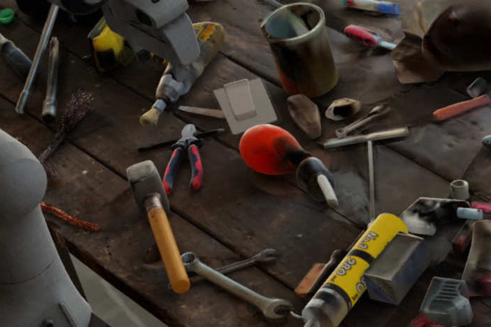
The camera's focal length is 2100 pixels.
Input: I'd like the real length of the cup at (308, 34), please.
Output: 0.16 metres
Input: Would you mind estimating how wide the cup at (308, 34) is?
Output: 0.10 metres
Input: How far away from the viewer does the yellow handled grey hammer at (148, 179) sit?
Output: 3.37 metres
